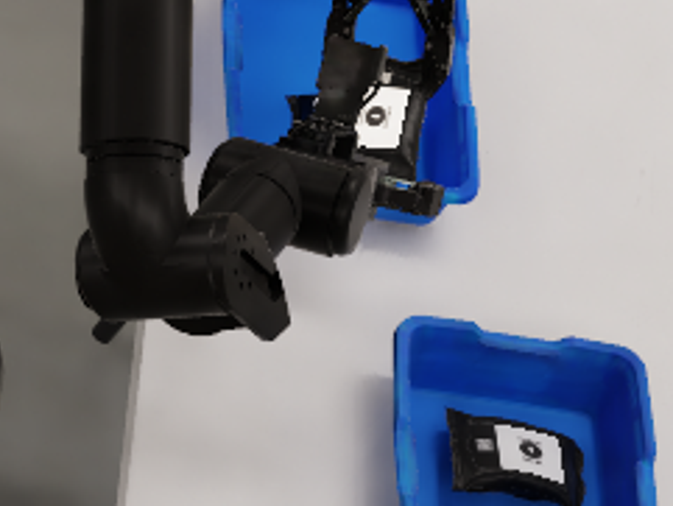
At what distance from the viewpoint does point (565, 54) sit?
4.682 m

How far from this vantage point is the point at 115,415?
5.220 meters

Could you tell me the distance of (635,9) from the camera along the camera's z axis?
4.748m

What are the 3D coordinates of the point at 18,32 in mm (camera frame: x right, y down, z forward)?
(-366, -254, 5516)

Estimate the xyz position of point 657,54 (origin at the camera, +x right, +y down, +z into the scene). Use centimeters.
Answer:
(31.6, -19.5, 471.9)

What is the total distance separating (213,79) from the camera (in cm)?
452.7

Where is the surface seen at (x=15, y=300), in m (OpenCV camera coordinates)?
(-0.353, 0.052, 5.276)

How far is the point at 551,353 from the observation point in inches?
171.40

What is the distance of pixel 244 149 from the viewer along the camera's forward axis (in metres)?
3.885

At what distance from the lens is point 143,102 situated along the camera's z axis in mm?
3617

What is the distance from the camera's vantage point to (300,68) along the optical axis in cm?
456.5

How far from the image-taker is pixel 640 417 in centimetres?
432.9

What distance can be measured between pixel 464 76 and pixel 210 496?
53.6 centimetres
